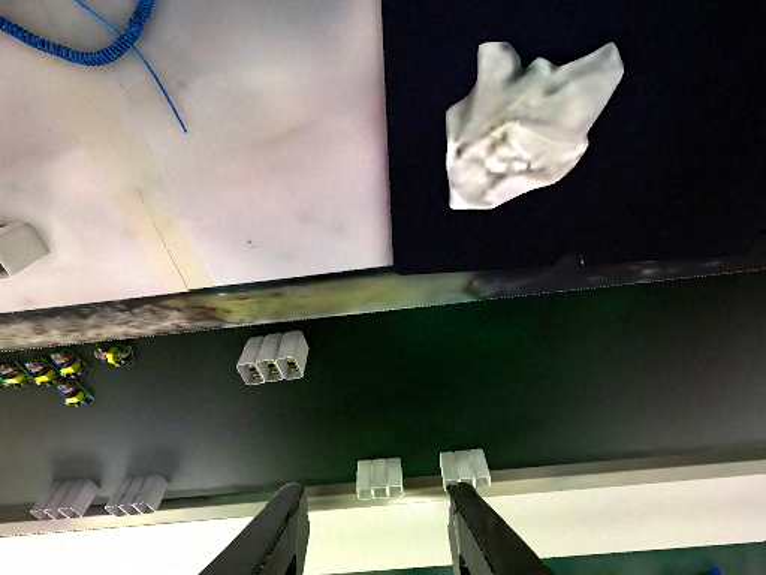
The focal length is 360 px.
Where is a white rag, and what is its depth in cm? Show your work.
Location: (506, 114)
Edges: (445, 125), (590, 125)
Size in the image = 590 - 445 = 145 px
Physical size ≈ 12.3 cm
Distance from the camera = focal length × physical size / size in the image = 360 × 12.3 / 145 = 30.5 cm
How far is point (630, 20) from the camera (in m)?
0.267
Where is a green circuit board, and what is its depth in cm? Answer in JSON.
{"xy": [78, 396], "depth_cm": 49.9}
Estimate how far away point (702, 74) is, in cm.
28.7
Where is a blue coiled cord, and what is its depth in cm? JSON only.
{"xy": [136, 24], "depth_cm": 25.9}
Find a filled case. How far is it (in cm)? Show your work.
Location: (249, 352)
Edges: (250, 338), (250, 384)
Size in the image = 384 - 338 = 46 px
Physical size ≈ 5.7 cm
Distance from the camera = focal length × physical size / size in the image = 360 × 5.7 / 46 = 44.6 cm
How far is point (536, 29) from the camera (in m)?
0.268
